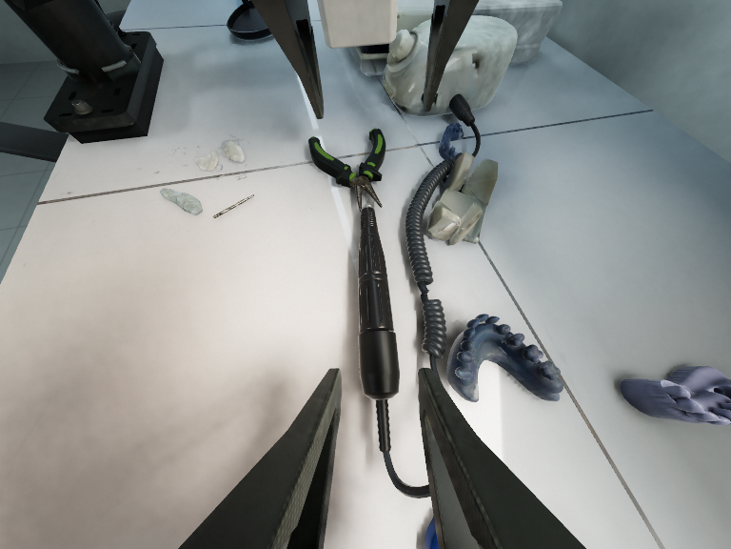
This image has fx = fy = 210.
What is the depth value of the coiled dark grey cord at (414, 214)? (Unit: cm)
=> Roughly 18.6 cm.
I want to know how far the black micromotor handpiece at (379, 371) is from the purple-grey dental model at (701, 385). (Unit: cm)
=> Roughly 21.1 cm.
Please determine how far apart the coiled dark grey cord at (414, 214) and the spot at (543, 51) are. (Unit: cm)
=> Roughly 48.1 cm.
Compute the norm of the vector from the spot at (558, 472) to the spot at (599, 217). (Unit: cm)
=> Roughly 22.9 cm.
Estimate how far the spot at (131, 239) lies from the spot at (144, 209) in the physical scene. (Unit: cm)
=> Roughly 3.3 cm.
